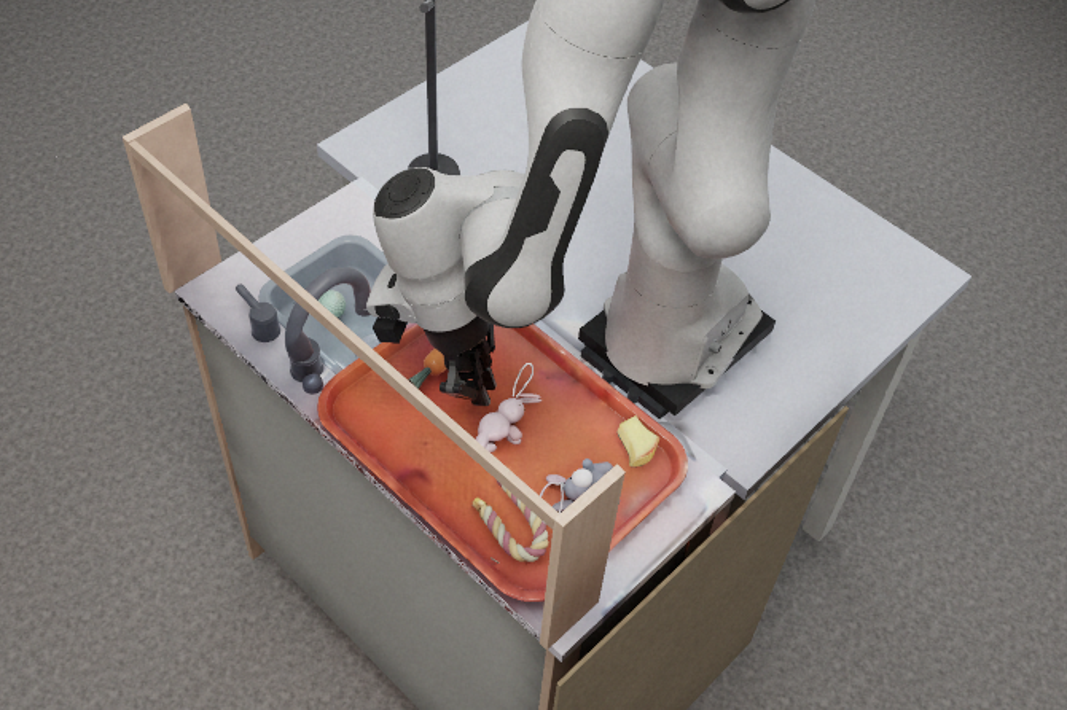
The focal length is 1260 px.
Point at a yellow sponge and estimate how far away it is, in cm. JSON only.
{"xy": [631, 435], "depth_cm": 155.9}
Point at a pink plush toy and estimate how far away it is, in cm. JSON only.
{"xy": [500, 425], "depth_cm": 155.1}
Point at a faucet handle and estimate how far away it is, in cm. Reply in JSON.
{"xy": [265, 327], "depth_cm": 162.6}
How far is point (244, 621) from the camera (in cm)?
219.2
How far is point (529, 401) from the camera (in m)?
1.588
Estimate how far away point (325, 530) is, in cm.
185.2
